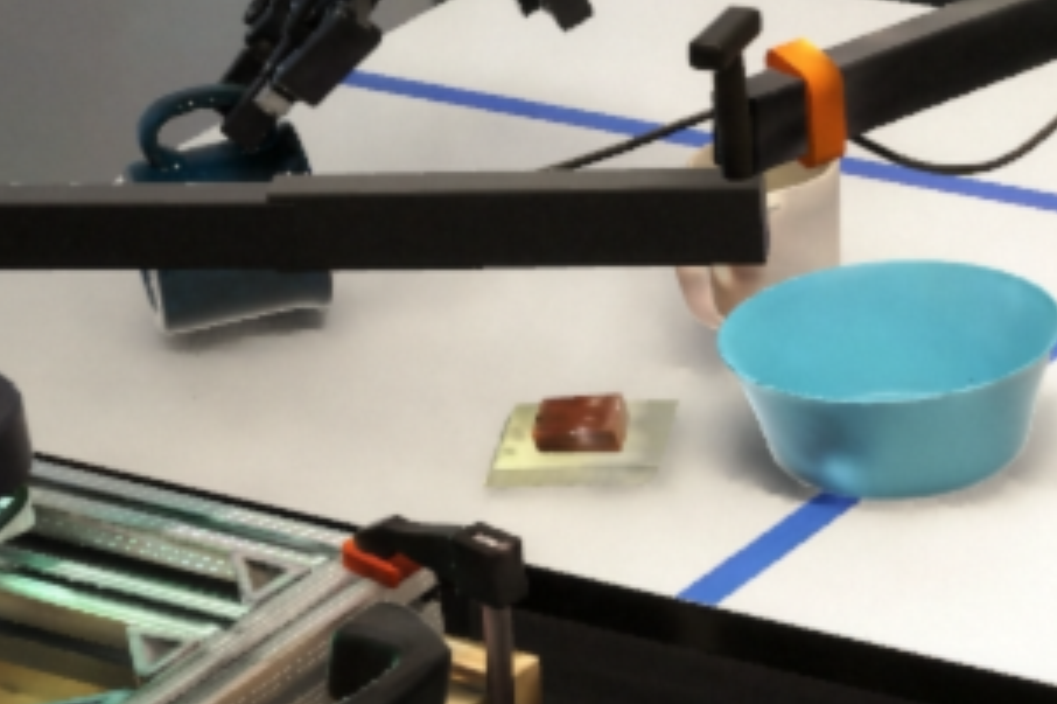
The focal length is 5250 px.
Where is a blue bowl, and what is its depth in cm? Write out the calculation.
Position in the image: (901, 341)
Opposite edges: (738, 380), (1043, 380)
Size in the image = 1043 - 738 = 305 px
True size: about 15.0 cm
Distance from the camera = focal length * true size / size in the image = 5250 * 15.0 / 305 = 258.2 cm
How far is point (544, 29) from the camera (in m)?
3.245
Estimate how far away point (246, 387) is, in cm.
276.8
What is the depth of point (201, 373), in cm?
278.8
